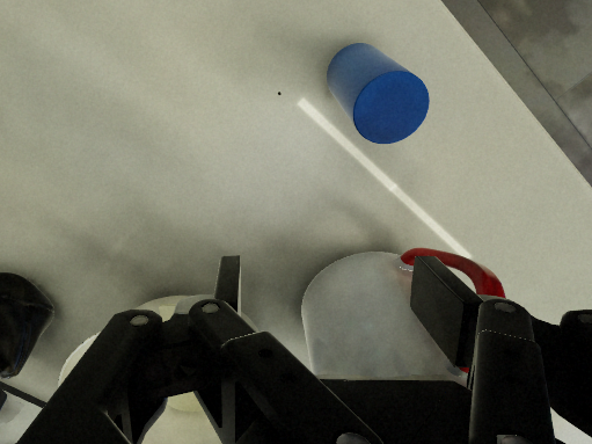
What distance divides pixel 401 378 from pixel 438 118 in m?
0.181

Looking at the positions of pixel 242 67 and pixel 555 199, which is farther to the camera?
pixel 555 199

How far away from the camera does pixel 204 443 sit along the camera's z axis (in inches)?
12.62

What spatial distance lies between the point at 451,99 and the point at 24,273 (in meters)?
0.278

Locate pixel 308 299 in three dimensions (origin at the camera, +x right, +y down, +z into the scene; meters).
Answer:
(0.007, 0.050, 0.290)

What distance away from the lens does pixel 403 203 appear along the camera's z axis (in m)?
0.276

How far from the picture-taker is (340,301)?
262mm

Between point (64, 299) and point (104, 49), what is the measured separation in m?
0.173

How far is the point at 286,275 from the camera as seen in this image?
29.6cm

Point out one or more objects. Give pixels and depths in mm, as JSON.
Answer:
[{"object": "blue cylinder", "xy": [368, 82], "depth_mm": 174}]

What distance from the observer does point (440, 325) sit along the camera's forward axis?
148 mm

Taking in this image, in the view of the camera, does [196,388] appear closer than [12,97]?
Yes

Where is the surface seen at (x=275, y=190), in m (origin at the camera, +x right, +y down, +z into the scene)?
(-0.013, -0.019, 0.261)

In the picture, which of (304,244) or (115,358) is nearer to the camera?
(115,358)

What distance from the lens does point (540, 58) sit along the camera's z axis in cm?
113.3

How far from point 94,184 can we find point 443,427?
0.221 metres

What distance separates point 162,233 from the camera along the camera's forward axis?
0.878 feet

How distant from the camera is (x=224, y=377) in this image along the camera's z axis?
0.099m
